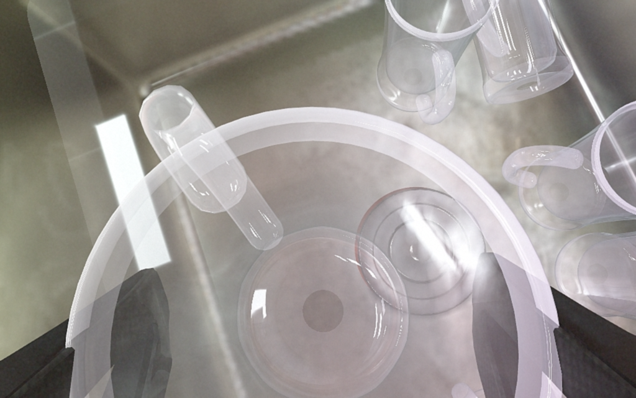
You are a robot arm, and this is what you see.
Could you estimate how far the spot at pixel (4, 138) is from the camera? About 223 millimeters from the camera.
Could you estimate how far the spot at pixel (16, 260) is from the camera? About 200 millimeters from the camera.
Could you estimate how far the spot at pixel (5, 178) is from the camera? About 213 millimeters from the camera.
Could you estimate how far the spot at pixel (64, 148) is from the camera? About 273 millimeters from the camera.
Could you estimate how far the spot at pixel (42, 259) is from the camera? About 217 millimeters from the camera.
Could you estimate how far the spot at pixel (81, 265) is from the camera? About 244 millimeters from the camera.
